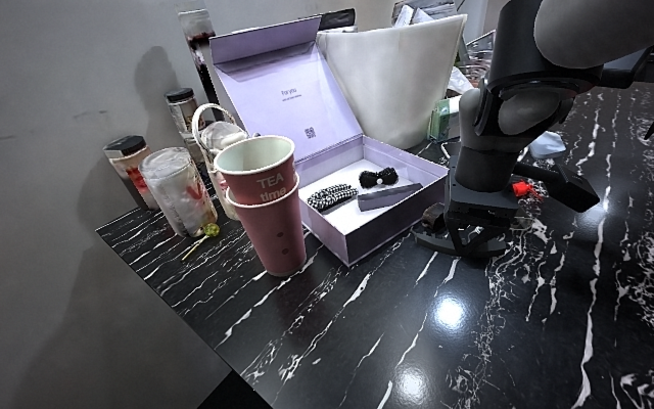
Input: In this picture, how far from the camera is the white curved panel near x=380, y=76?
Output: 548 millimeters
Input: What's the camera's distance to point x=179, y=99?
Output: 574 millimeters
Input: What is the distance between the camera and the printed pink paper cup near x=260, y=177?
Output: 297 millimeters
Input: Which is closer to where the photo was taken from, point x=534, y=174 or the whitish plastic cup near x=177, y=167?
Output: Point x=534, y=174
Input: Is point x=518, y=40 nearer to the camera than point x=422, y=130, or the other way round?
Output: Point x=518, y=40
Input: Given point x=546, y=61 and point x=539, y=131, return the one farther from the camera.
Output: Point x=539, y=131
